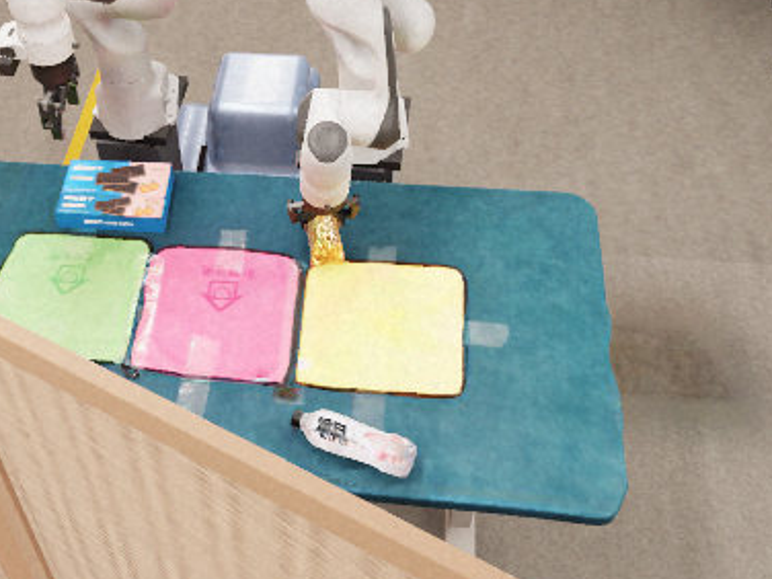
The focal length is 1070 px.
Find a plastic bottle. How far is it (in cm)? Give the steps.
Pixel: (352, 432)
Endpoints: (300, 420), (412, 461)
Size in pixels = √((412 - 300)² + (461 - 420)²) = 119 px
Actual size ≈ 19.6 cm
Depth = focal length · actual size / size in pixels = 1070 · 19.6 / 119 = 176.2 cm
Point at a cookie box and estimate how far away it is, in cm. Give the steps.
Pixel: (91, 214)
Endpoints: (55, 210), (166, 215)
Size in pixels = √((166 - 55)² + (215 - 210)²) = 111 px
Actual size ≈ 22.2 cm
Depth = focal length · actual size / size in pixels = 1070 · 22.2 / 111 = 214.0 cm
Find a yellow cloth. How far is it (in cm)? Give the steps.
Pixel: (341, 317)
Endpoints: (302, 321), (461, 332)
Size in pixels = √((461 - 302)² + (332 - 321)²) = 159 px
Actual size ≈ 28.9 cm
Depth = focal length · actual size / size in pixels = 1070 · 28.9 / 159 = 194.5 cm
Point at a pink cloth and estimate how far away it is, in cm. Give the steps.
Pixel: (206, 325)
Endpoints: (137, 311), (291, 323)
Size in pixels = √((291 - 137)² + (323 - 311)²) = 154 px
Actual size ≈ 28.7 cm
Depth = focal length · actual size / size in pixels = 1070 · 28.7 / 154 = 199.4 cm
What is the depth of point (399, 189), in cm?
216.6
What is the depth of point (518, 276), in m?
2.006
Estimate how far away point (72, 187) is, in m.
2.151
